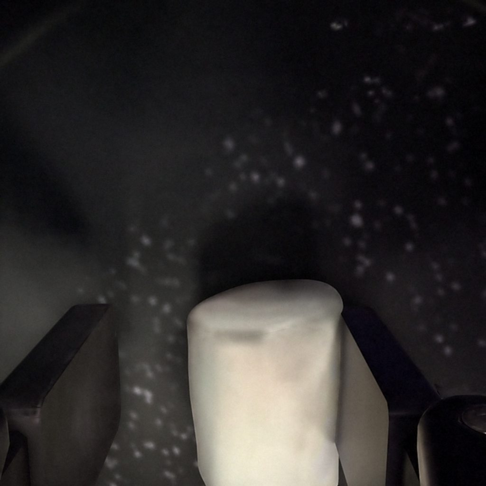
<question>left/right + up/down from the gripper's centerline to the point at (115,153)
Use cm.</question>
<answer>left: 2.0cm and up: 3.4cm</answer>
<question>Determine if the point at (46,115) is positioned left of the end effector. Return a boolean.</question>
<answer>true</answer>
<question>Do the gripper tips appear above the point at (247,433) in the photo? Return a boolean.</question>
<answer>true</answer>
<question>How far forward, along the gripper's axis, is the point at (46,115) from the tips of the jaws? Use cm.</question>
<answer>~1.4cm</answer>
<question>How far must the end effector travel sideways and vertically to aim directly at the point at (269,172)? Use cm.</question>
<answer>right: 0.8cm and up: 3.1cm</answer>
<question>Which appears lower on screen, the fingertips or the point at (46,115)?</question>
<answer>the fingertips</answer>
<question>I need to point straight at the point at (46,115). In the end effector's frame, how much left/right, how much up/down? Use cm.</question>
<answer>left: 3.2cm and up: 4.1cm</answer>
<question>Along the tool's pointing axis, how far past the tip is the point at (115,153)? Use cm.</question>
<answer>~1.4cm</answer>
